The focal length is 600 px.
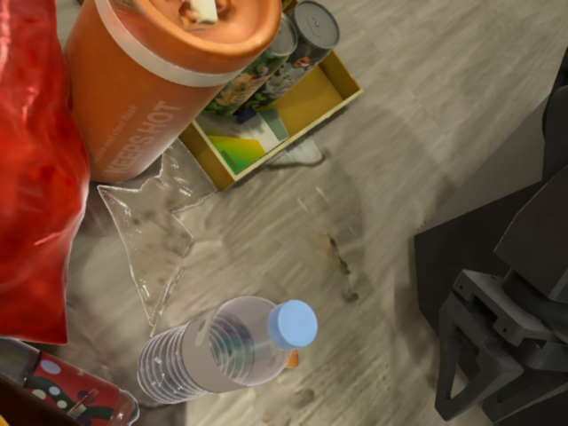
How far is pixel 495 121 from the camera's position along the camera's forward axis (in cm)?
96.9

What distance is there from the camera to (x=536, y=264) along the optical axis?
376 mm

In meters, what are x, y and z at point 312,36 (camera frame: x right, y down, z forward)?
(0.027, -0.167, 0.573)

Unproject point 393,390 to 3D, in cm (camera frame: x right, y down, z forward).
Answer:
(12.2, 19.7, 66.9)

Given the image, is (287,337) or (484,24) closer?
(287,337)

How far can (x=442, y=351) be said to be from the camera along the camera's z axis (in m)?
0.43

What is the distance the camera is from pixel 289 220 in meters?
0.67

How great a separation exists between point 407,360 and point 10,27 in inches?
20.80

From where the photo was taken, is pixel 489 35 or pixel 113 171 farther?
pixel 489 35

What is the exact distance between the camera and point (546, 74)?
3.663 ft

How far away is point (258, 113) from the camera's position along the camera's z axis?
0.66m

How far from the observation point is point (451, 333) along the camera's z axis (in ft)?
1.37

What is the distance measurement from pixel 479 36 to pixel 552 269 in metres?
0.77

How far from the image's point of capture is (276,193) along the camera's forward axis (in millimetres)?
674

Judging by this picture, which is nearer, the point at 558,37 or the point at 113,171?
the point at 113,171

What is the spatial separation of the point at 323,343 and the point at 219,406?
5.45 inches

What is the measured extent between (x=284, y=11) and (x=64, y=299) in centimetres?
47.3
